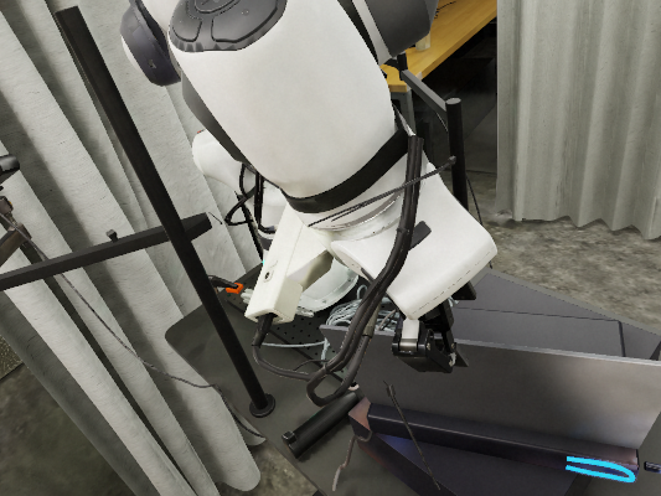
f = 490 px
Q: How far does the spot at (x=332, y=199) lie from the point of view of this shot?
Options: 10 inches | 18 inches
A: 10 inches
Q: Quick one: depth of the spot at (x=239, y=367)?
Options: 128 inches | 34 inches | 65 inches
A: 34 inches
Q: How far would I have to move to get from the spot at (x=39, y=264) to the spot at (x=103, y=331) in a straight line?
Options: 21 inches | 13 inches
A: 21 inches
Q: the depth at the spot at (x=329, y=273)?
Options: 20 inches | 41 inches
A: 41 inches
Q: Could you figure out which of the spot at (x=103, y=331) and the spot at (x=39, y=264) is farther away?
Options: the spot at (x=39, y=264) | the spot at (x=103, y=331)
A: the spot at (x=103, y=331)
